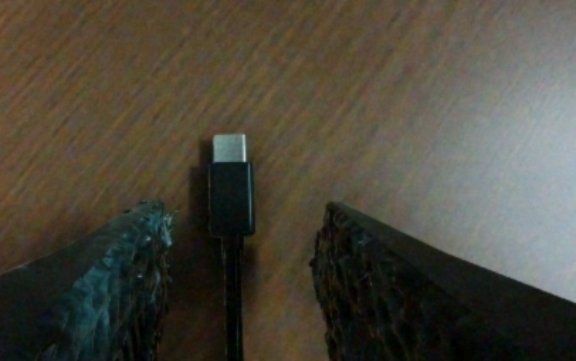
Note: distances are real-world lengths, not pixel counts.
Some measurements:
From the spot at pixel (447,26) to the spot at pixel (206,107) it is 70 millimetres.
As far as I can tell, the spot at pixel (447,26) is 128 millimetres from the camera.
The estimated depth of the spot at pixel (569,105) from the camera is 126 millimetres.
The depth at the spot at pixel (498,137) is 122 millimetres.
The spot at pixel (148,76) lies at a distance from the spot at pixel (498,137) of about 93 millimetres.
In camera coordinates, the spot at pixel (206,107) has a depth of 113 millimetres.
As the crow flies, the spot at pixel (569,105) to the spot at pixel (555,259) is 41 millimetres.
